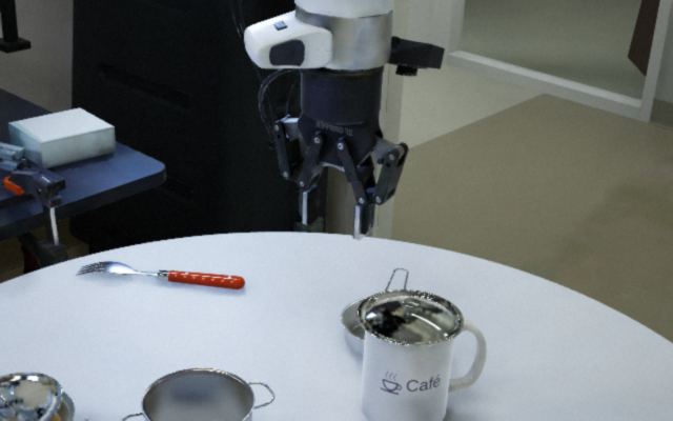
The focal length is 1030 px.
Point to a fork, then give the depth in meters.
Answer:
[203, 279], 1.160 meters

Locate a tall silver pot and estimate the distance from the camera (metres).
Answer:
(188,402), 0.912 metres

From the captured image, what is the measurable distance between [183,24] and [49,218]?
3.309ft

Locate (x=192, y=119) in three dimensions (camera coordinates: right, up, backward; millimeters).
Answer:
(-309, 196, -2211)

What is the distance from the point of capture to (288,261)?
4.033 ft

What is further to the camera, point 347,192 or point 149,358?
point 347,192

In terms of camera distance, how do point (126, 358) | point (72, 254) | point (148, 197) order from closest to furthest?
point (126, 358), point (148, 197), point (72, 254)

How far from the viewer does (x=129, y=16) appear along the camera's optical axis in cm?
225.1

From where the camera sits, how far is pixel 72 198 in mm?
1261

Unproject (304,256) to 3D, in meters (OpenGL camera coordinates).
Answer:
(-0.039, -0.055, -1.243)

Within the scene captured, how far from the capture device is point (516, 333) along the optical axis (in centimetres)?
110.8

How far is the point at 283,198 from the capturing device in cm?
237.8

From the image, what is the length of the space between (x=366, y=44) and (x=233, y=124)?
1.304 metres

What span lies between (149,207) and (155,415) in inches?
61.50

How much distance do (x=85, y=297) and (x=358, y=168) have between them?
0.360 metres

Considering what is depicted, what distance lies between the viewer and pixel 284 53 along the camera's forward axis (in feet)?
2.918

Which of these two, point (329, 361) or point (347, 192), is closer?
point (329, 361)

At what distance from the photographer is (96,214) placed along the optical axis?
2.578 meters

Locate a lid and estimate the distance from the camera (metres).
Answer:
[414, 311], 0.928 metres

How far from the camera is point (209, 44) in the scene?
6.899 feet

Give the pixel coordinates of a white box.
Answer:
(52, 147)
